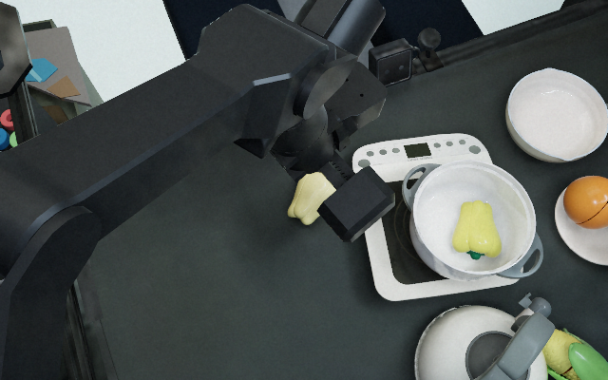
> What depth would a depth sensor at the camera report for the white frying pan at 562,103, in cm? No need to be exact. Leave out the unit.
68
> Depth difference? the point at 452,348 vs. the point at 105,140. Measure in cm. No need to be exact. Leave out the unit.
28
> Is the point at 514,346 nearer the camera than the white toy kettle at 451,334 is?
Yes
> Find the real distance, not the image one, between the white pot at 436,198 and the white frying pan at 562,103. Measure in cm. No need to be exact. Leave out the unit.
23
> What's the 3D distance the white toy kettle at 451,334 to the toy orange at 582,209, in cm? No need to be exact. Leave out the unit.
20
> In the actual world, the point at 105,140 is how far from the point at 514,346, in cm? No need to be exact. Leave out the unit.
36
